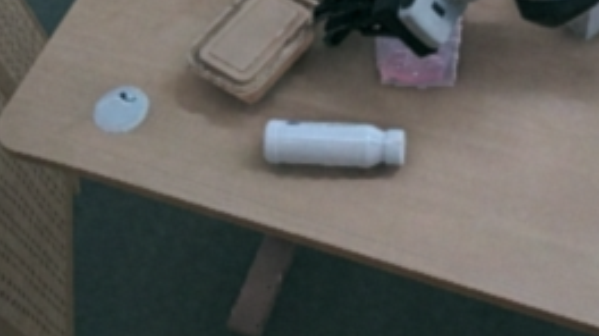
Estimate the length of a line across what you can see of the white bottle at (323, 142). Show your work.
True size ≈ 14.8 cm
Edge pixels: (263, 140), (385, 146)
Size in pixels = √((385 − 263)² + (146 − 140)²) = 122 px
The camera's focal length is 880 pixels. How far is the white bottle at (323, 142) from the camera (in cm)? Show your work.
Depth = focal length × true size ÷ size in pixels = 880 × 14.8 ÷ 122 = 106.8 cm
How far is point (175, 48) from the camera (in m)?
1.243
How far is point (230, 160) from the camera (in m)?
1.120
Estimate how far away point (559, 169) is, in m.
1.033
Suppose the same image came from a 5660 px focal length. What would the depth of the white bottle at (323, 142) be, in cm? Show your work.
Depth = focal length × true size ÷ size in pixels = 5660 × 14.8 ÷ 122 = 686.6 cm
